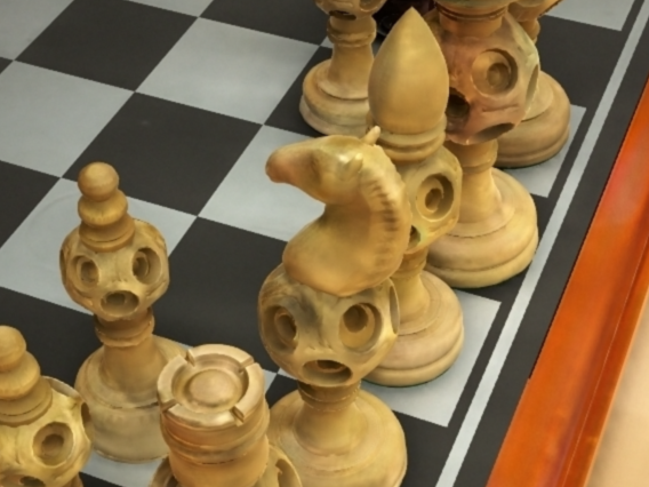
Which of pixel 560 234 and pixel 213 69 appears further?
pixel 213 69

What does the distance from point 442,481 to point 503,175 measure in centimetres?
8.6

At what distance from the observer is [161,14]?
388 millimetres

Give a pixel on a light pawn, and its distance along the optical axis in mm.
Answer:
(11,439), 210 mm

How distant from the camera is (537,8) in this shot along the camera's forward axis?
0.30m

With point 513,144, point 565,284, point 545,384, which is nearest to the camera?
point 545,384

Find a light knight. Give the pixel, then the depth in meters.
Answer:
[347,309], 0.224 meters

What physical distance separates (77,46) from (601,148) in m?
0.15

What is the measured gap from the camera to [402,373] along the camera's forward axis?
0.28 metres

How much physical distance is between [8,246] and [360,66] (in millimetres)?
101

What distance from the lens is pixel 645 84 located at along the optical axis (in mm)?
362

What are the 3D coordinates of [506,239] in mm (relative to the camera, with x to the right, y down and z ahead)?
(42, -1, 301)

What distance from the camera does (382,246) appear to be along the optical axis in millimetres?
213

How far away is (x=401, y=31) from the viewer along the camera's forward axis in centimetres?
23.1

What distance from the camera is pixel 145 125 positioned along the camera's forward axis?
35.0 cm

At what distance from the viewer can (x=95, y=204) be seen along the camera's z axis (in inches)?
9.25

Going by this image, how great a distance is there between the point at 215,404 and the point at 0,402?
0.04m

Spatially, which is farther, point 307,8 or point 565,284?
point 307,8

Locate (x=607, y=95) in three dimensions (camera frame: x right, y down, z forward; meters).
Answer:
(0.078, -0.041, 0.358)
